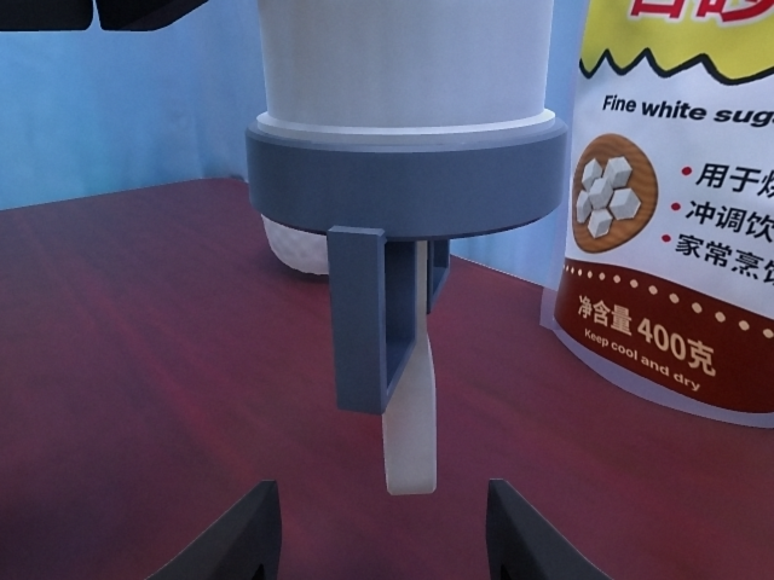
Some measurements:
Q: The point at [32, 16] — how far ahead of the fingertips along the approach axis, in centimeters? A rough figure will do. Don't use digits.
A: two centimetres
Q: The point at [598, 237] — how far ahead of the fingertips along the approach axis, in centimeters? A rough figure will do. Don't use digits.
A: seventeen centimetres
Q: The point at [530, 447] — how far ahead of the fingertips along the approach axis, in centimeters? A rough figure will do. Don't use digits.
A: ten centimetres
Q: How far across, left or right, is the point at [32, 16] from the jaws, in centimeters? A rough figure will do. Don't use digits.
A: six centimetres to the left
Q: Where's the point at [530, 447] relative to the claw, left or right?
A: right
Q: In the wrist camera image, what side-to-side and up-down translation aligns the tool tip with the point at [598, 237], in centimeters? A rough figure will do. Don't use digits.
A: ten centimetres to the right; zero centimetres up
